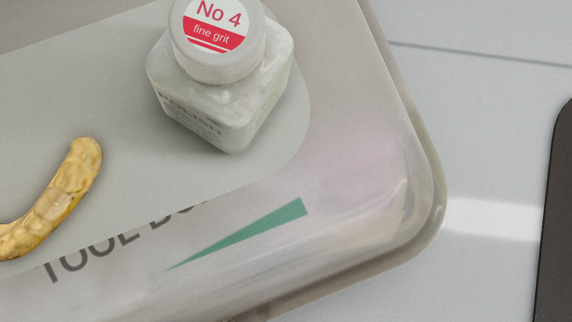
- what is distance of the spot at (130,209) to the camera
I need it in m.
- 0.243 m.
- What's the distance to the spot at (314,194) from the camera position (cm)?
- 24.9 cm.
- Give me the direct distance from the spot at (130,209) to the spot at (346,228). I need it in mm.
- 89 mm.
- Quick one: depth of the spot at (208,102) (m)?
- 0.203 m.
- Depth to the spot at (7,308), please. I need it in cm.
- 23.6 cm.
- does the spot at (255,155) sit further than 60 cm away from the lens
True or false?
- False.
